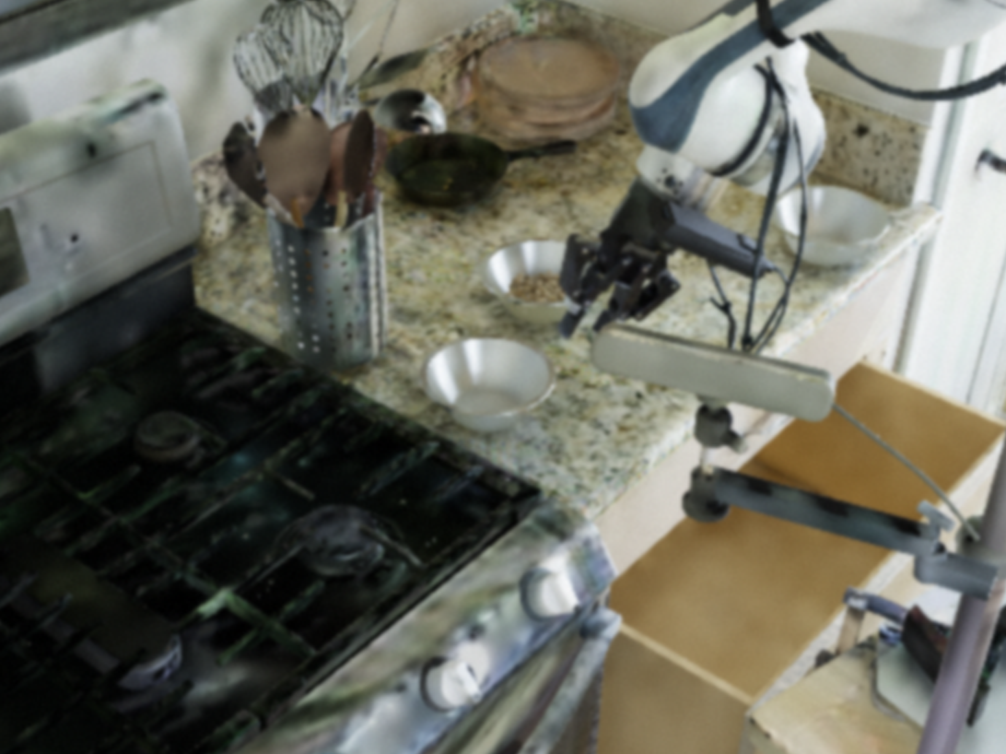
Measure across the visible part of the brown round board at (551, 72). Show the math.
Real size ≈ 19.0 cm
Endpoints: (478, 72), (621, 72)
Size in pixels = 621 − 478 = 143 px
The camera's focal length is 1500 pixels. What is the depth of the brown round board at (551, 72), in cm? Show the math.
Depth = focal length × real size / size in pixels = 1500 × 19.0 / 143 = 199.3 cm
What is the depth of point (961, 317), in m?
2.31
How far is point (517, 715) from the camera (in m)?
1.44
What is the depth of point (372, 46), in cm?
192.8
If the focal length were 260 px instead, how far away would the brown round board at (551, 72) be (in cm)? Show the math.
Depth = focal length × real size / size in pixels = 260 × 19.0 / 143 = 34.5 cm
